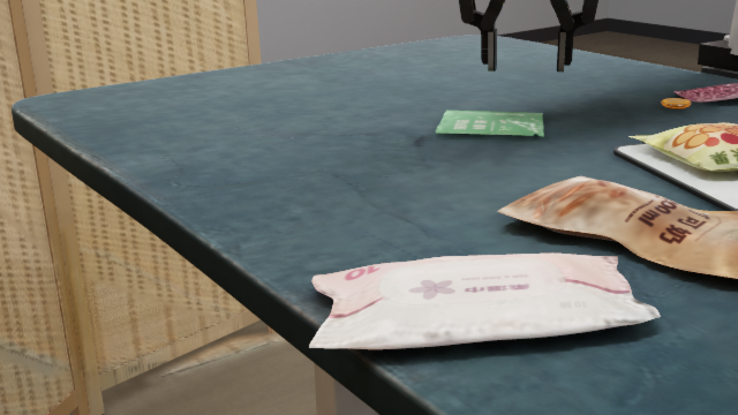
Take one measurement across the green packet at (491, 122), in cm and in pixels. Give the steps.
Physical size: about 9.9 cm
Edge pixels: (440, 121), (543, 124)
Apparent size = sqrt((543 - 440)^2 + (124 - 121)^2) = 103 px
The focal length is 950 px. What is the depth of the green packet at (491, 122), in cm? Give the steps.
Distance from the camera = focal length * physical size / apparent size = 950 * 9.9 / 103 = 91.3 cm
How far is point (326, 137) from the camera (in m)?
0.899
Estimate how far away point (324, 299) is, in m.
0.558
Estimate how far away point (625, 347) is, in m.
0.492
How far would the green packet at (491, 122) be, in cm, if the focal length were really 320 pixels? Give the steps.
Distance from the camera = focal length * physical size / apparent size = 320 * 9.9 / 103 = 30.8 cm
